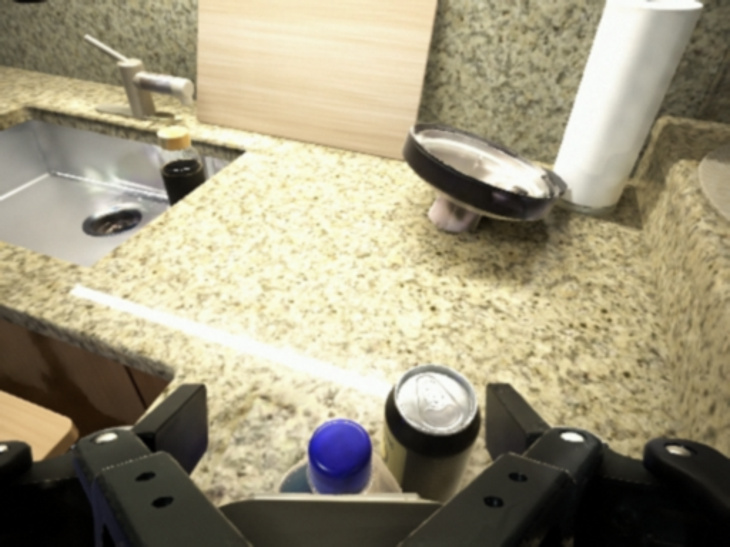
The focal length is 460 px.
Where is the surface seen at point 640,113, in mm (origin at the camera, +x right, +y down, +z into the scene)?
(367, -213, 608)

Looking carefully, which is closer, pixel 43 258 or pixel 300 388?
pixel 300 388

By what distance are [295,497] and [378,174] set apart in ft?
2.462

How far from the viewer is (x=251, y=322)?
0.518 metres

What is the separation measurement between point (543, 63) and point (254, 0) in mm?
525

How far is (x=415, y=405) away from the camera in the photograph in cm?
30.1

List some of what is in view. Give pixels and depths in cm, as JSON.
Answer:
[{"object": "white upright cylinder", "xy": [600, 211], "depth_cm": 70.7}, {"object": "paper towel roll", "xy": [646, 64], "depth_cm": 56.9}]

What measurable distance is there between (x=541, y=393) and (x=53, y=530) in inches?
17.30

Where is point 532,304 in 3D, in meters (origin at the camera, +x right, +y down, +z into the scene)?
(0.203, 0.037, 0.554)

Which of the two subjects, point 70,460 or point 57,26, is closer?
point 70,460

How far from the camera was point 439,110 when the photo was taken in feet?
2.834

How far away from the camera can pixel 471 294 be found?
0.565 meters

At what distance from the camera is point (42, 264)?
1.925ft

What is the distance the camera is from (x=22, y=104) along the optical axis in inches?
39.40

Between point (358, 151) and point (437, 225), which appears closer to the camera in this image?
point (437, 225)

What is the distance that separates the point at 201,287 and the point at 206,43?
1.897 ft

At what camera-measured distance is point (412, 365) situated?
1.566ft

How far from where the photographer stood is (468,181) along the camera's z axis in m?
0.550
